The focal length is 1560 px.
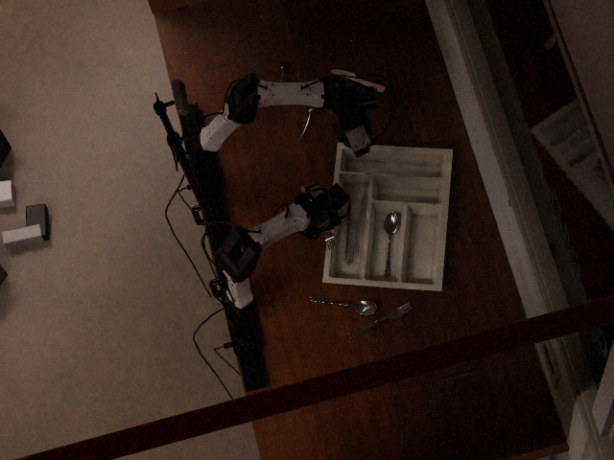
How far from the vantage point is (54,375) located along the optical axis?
5.14 m

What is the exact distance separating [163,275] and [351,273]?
104.2cm

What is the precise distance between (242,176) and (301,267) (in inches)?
13.28

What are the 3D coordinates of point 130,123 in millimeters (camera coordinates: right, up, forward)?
(-616, 375, 5469)

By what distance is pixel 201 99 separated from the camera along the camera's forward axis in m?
4.64

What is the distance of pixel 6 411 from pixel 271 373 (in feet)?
3.97

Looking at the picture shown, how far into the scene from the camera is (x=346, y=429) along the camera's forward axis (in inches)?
166.27

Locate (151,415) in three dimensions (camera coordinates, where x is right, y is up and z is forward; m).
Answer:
(-0.505, -0.601, 5.057)

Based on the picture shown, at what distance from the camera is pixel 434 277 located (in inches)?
171.15

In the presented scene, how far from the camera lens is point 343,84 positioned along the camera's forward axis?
13.742 ft

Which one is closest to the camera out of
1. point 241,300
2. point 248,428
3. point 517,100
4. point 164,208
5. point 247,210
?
point 517,100

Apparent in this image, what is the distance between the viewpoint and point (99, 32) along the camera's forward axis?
18.441 feet

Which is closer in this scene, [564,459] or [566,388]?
[566,388]

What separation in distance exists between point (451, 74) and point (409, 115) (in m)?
0.17

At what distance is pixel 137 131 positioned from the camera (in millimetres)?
5454

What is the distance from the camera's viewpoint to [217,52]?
4.70 m

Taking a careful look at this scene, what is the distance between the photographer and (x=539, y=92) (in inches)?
139.71

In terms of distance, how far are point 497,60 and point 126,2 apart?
2.05m

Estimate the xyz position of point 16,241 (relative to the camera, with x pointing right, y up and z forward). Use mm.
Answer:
(-981, -41, 5281)

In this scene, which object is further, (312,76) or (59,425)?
(59,425)

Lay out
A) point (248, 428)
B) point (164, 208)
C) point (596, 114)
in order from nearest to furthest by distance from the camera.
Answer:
point (596, 114)
point (248, 428)
point (164, 208)

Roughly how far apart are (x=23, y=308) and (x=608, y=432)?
225.3 cm

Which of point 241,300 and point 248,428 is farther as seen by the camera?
point 248,428
